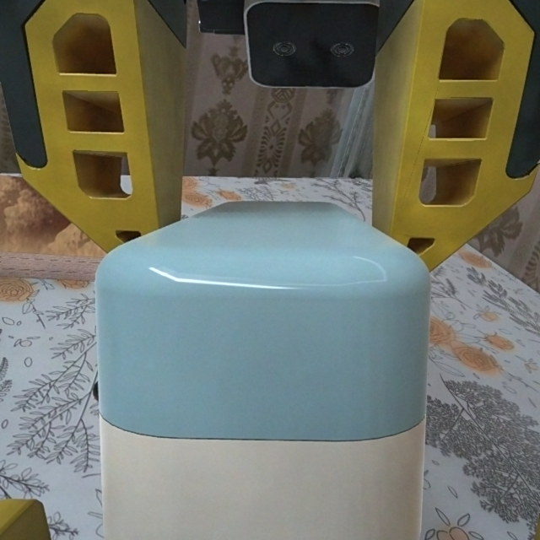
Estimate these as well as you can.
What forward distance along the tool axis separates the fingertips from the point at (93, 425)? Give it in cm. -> Estimated 18.1 cm.
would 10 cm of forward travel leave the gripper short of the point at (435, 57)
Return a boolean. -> false
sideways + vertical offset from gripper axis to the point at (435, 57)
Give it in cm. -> To center the point at (435, 57) on the tool axis, the gripper moves 2.4 cm to the right and 5.9 cm up.
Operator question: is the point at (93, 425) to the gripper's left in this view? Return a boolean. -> true
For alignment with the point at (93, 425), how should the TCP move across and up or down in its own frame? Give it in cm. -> To line the gripper up with the point at (93, 425) in its own frame, it should move 9.4 cm to the left and 13.0 cm down.
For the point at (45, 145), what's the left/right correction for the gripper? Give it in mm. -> Roughly 45 mm to the left for the point at (45, 145).
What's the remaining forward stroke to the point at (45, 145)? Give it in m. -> 0.048 m more.
